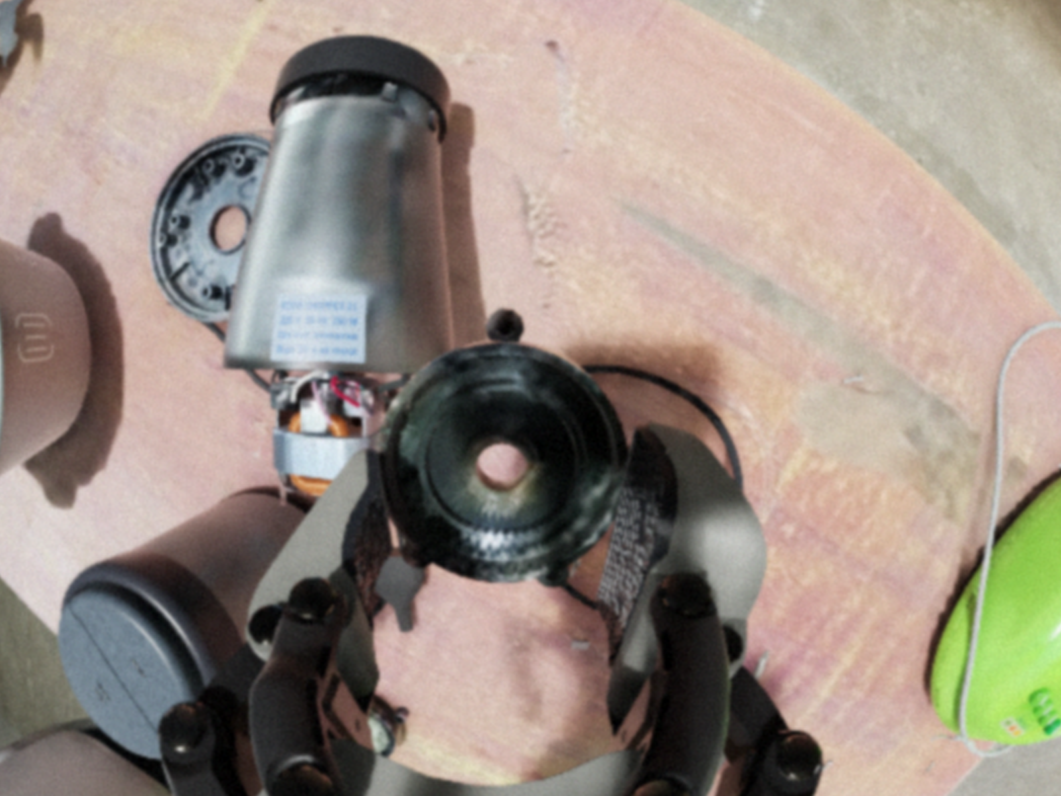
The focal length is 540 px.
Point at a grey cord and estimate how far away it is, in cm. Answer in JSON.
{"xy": [1022, 338], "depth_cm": 22.8}
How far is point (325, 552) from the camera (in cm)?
9.5
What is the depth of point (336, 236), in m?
0.174
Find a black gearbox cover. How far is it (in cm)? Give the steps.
Position in the image: (473, 384)
Edge pixels: (403, 386), (590, 549)
Size in pixels = √((590 − 403)² + (549 − 386)²) = 248 px
Actual size ≈ 5.8 cm
Distance = focal length × actual size / size in pixels = 540 × 5.8 / 248 = 12.6 cm
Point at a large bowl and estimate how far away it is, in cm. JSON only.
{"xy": [14, 332], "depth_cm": 20.1}
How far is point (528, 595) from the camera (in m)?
0.283
